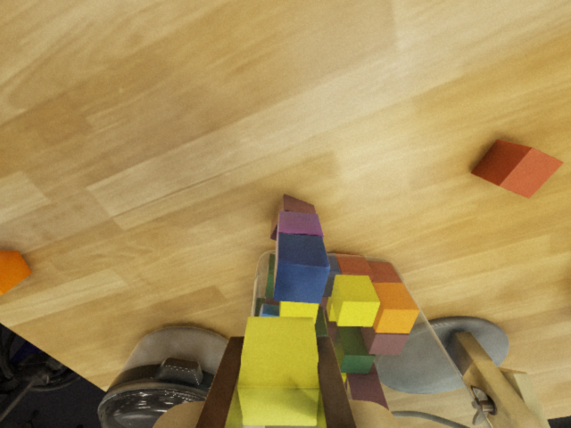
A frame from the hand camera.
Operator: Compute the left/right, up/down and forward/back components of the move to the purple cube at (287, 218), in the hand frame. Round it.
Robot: right by 0 centimeters, then up by 5 centimeters, then forward by 5 centimeters
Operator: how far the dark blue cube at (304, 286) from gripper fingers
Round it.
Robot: ~3 centimeters
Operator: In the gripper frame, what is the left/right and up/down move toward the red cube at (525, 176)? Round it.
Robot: right by 15 centimeters, then up by 8 centimeters
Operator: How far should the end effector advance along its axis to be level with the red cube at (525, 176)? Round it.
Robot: ~6 centimeters
